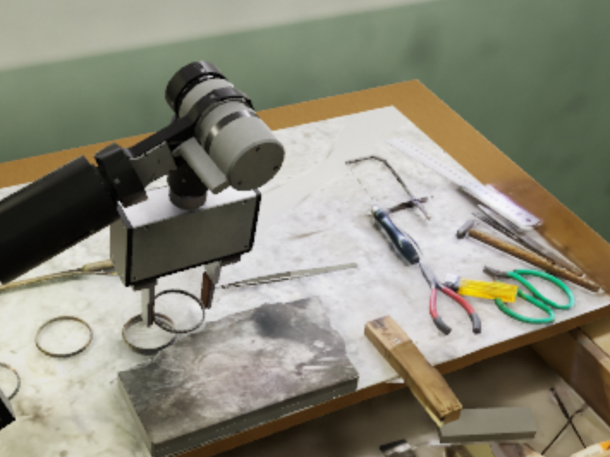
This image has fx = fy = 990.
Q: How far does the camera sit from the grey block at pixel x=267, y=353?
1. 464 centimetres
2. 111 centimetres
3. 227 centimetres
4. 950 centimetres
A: 2
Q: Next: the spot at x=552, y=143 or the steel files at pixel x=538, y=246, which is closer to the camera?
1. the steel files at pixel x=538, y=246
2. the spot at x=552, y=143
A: 1
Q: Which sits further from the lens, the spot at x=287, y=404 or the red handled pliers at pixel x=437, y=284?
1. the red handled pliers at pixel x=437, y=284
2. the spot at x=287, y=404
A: 1
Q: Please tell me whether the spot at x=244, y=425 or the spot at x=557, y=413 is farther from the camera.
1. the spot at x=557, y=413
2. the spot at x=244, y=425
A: 1
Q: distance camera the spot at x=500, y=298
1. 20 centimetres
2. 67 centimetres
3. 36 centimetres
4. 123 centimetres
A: 4
